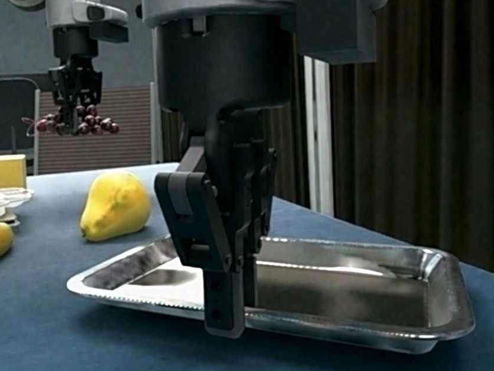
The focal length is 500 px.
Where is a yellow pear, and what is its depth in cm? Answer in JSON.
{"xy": [102, 215], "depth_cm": 54.3}
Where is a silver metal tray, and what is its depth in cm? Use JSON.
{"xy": [395, 297], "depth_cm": 34.1}
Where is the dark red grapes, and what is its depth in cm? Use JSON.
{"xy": [98, 126], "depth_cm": 84.1}
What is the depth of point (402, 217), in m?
0.673
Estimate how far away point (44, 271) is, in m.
0.455
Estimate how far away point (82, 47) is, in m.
0.803
